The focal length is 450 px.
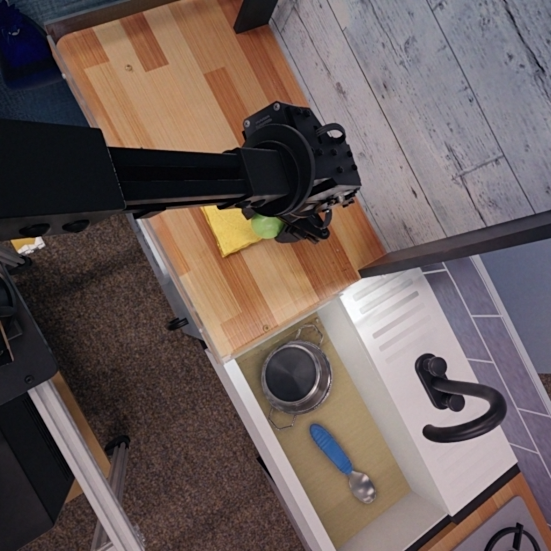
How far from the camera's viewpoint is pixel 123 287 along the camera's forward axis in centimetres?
97.9

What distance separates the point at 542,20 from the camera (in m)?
0.280

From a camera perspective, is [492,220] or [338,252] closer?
[492,220]

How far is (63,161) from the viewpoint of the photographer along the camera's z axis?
0.134m

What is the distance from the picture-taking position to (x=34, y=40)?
1.525 ft

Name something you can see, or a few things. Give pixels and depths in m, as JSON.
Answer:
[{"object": "silver pot", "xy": [305, 377], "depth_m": 0.629}, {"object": "spoon", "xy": [367, 489], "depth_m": 0.628}]

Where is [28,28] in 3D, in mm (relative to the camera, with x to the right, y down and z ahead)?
(-257, -257, 465)

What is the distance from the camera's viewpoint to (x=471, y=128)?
365 mm

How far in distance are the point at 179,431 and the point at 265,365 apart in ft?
1.640

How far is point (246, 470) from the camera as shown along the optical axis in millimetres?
1018

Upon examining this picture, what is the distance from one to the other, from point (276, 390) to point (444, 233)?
309 millimetres

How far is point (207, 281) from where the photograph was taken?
50.3 centimetres

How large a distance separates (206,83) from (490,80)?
0.319 metres

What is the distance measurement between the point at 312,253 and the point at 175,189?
0.377 m

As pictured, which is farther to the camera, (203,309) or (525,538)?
(525,538)

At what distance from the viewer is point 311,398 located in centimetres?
62.4

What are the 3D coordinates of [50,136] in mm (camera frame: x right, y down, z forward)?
(-67, -41, 132)

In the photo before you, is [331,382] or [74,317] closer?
[331,382]
